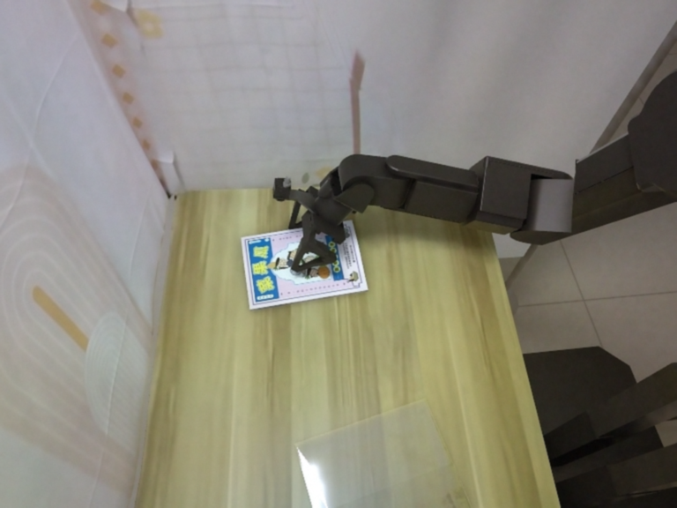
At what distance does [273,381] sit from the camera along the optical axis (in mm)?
806

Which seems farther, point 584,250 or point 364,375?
point 584,250

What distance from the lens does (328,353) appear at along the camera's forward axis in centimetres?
83.2

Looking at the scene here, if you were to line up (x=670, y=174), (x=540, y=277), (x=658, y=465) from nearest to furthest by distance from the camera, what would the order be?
1. (x=670, y=174)
2. (x=658, y=465)
3. (x=540, y=277)

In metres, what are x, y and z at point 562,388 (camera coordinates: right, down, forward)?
(0.574, 0.344, 1.308)

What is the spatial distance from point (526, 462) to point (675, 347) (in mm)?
1202

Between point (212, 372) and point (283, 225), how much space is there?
30.0 centimetres

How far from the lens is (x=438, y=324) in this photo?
2.830ft

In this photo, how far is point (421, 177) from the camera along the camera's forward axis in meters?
0.785

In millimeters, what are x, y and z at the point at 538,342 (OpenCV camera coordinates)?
(640, 284, 1640)

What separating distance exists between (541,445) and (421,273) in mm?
330

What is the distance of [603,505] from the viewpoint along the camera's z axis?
1.169 meters

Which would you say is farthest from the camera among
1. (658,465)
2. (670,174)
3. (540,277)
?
(540,277)

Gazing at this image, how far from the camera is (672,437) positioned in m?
1.496

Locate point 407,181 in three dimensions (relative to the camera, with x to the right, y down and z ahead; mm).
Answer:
(107, -112, 790)

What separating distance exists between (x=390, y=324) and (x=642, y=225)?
1476 millimetres

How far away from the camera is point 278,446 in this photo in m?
0.755

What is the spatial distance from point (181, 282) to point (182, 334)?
0.098 m

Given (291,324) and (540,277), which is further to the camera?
(540,277)

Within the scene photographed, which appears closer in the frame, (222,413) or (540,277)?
(222,413)

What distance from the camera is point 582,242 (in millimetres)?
1843

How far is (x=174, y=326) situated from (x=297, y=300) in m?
0.209

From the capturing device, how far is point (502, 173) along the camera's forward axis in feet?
2.629
